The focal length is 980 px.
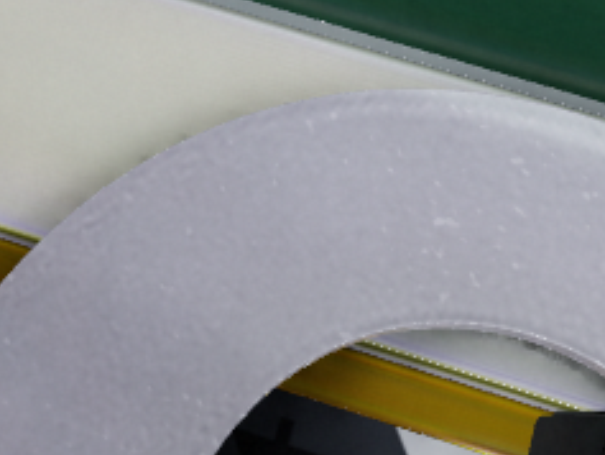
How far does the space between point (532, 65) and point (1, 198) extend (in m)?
0.12

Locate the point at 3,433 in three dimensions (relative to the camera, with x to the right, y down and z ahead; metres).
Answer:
(-0.050, 0.035, 0.162)

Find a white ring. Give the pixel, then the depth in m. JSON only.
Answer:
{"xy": [116, 394], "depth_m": 0.167}

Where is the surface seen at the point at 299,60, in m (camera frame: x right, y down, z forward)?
(-0.001, -0.035, 0.204)

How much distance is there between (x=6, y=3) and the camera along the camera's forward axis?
0.662 feet

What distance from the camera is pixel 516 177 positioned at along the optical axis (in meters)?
0.19

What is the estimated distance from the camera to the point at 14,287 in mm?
170

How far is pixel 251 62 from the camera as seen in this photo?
0.20 metres

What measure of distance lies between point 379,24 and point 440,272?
6.0 cm

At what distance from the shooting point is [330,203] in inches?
7.29

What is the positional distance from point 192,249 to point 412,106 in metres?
0.05

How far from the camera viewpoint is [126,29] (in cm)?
20.2

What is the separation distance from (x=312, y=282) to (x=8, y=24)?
0.09 m

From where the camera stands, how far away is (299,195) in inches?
7.27

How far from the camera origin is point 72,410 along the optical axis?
0.541 feet
